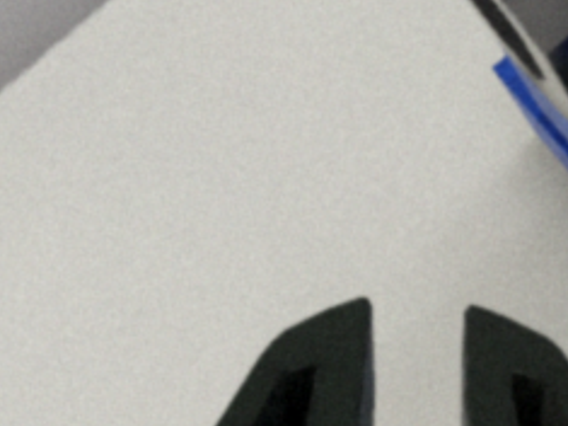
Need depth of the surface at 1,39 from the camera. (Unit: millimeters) 363 mm
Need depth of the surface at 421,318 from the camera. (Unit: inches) 9.5 in
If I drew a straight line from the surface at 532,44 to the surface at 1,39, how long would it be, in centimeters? 27.2 cm
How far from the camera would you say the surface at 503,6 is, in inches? 4.8 in
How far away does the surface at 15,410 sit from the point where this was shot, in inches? 11.8 in
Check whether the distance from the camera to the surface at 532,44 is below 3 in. No
